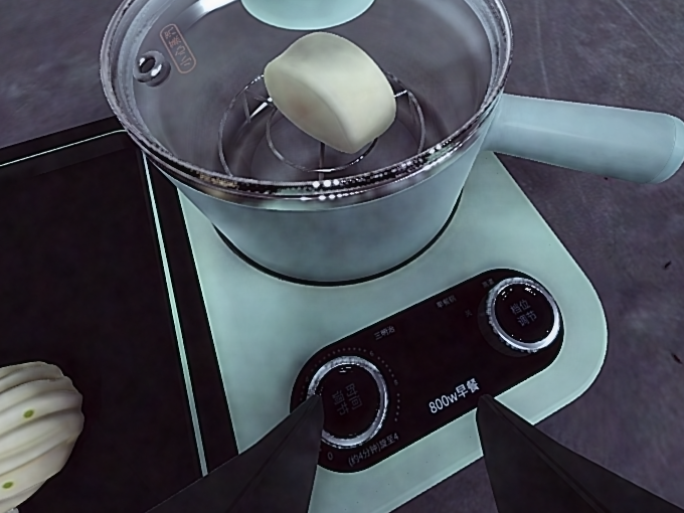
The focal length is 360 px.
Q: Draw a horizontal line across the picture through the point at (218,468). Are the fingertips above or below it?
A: above
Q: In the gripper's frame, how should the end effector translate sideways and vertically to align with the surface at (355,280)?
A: left 2.0 cm and down 1.9 cm
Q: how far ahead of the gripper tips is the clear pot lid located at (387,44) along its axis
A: approx. 6.6 cm
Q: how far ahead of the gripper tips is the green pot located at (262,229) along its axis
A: approx. 4.5 cm
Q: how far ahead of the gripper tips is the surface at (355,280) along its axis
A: approx. 8.0 cm
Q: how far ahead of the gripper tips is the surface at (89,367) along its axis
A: approx. 4.5 cm
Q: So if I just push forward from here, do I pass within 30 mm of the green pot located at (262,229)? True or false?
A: false
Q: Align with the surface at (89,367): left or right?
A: left
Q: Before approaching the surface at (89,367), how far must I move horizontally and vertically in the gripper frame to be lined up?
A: left 14.5 cm and down 4.3 cm
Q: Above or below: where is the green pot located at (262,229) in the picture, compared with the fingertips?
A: above
